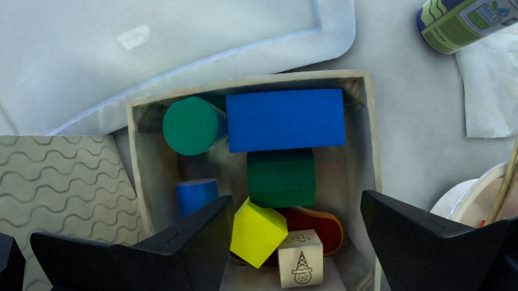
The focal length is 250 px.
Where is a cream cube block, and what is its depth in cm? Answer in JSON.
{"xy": [293, 263], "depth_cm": 14.0}
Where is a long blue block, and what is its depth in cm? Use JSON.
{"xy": [264, 129], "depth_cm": 12.1}
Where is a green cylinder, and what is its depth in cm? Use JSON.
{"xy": [201, 127], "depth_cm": 11.7}
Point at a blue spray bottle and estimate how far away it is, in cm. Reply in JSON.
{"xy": [509, 1], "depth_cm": 7.5}
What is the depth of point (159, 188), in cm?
14.1
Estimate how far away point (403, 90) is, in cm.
17.7
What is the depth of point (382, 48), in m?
0.173
